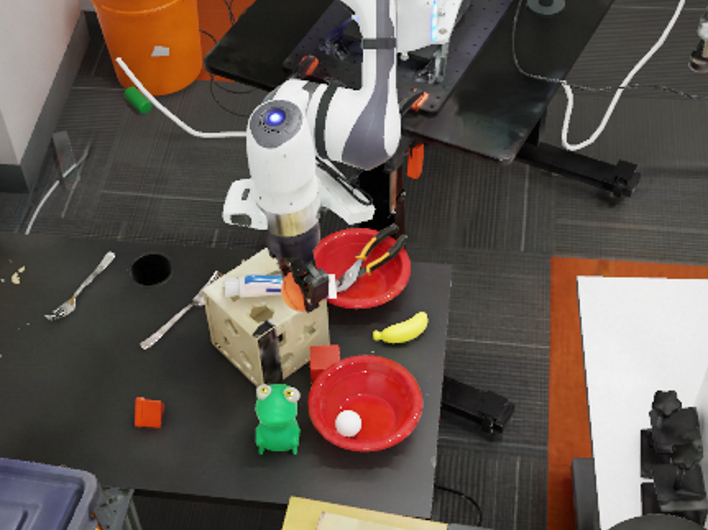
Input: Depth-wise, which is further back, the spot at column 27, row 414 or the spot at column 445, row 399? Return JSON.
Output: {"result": "spot at column 445, row 399"}
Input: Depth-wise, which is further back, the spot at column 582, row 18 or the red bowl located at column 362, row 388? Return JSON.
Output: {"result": "spot at column 582, row 18"}
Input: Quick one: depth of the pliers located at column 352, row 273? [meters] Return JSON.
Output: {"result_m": 2.10}
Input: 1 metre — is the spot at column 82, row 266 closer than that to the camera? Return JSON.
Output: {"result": false}
